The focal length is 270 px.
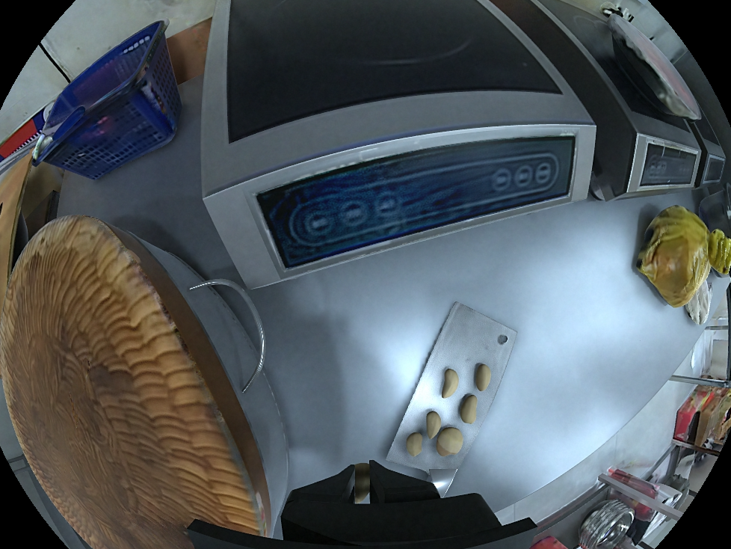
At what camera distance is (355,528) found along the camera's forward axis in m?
0.060

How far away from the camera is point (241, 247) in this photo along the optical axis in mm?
183

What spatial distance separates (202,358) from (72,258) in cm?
17.6

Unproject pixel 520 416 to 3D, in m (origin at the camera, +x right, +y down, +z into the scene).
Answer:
(0.190, 0.173, 0.267)

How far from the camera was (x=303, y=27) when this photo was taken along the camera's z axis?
0.184 m

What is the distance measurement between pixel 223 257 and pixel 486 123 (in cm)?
29.6

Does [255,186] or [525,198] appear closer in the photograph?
[255,186]

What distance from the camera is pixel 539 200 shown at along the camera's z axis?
214 mm

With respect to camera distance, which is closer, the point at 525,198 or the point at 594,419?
the point at 525,198

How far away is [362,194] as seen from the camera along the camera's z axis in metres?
0.181

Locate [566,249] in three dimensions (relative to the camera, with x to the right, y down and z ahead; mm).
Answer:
(269, -34, 300)

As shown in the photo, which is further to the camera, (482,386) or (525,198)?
(482,386)

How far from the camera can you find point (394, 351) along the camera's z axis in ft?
0.912

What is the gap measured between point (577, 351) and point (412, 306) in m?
0.243

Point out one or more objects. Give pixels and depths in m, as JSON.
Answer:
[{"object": "round brown wooden board", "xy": [143, 408], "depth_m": 0.141}, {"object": "blue plastic basket", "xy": [113, 129], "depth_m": 0.230}, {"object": "silver induction cooker", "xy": [356, 177], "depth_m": 0.173}, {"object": "yellow plastic bag", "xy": [664, 268], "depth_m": 0.251}]

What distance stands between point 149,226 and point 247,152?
25.6cm

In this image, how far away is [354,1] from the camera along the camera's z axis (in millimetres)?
193

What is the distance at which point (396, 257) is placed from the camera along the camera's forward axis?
0.293 metres
